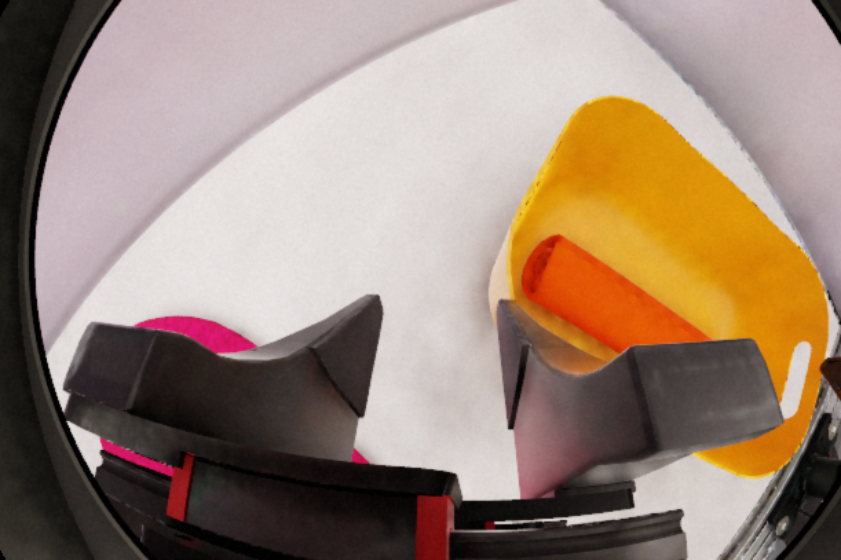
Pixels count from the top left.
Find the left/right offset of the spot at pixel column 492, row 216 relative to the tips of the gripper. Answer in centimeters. 3 cm right, approximately.
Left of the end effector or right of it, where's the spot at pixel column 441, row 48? I'm going with left.
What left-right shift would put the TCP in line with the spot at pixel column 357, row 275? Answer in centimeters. 8 cm left, more or less.
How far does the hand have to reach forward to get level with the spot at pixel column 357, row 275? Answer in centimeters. Looks like 10 cm.
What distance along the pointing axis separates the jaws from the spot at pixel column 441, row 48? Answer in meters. About 0.34 m along the axis.
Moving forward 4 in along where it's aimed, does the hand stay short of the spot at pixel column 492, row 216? Yes
